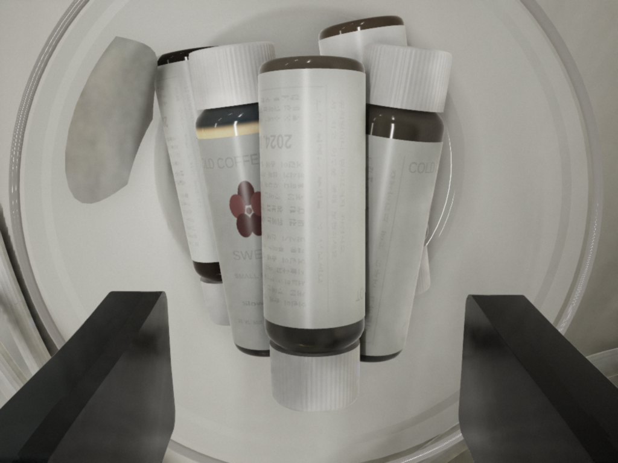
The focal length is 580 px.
The Euclidean distance from the gripper fingertips to the small bottle @ <313, 96> is 5.7 cm.
Horizontally, the point at <153, 72> is offset from the gripper to the left.
The z-distance from the camera to the point at <153, 72> is 15.1 cm.
For the tool tip to get to the point at <184, 444>, move it 4.6 cm left, 8.9 cm down and 10.4 cm forward.
The gripper, to aim squarely at the point at <153, 72>, must move in the image up.
Projected onto the approach axis, the distance from the fingertips to the point at <371, 113> comes to 6.0 cm.
Relative to the end effector, the point at <371, 113> falls on the right.
